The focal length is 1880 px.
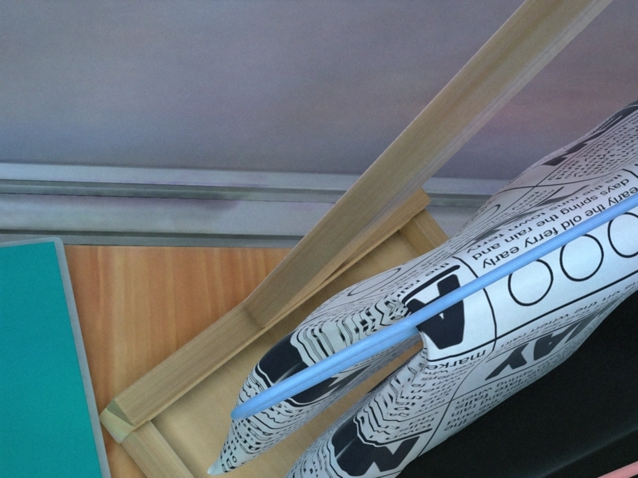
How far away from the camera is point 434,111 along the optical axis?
76.0 centimetres

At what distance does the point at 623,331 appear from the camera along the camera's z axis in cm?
83.3

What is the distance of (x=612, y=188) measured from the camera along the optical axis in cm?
71.2

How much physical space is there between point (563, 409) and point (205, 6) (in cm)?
27.8

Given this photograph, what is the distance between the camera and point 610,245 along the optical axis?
0.70 m

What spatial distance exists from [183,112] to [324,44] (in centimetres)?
10.8

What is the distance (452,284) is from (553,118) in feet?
1.46

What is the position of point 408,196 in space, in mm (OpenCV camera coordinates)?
(42, -20, 884)

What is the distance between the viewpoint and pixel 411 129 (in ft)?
2.56

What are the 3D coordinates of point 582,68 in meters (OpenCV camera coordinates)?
(0.146, -0.094, 1.040)

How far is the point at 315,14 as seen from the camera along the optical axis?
0.93m

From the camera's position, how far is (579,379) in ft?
2.60

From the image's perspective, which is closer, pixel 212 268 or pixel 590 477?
pixel 590 477

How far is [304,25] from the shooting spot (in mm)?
946

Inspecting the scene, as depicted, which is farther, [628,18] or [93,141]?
[93,141]

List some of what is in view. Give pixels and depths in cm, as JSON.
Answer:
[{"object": "blue hanger", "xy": [346, 357], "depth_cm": 63.8}]

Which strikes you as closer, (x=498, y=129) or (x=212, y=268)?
(x=212, y=268)

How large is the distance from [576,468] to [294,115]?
15.82 inches
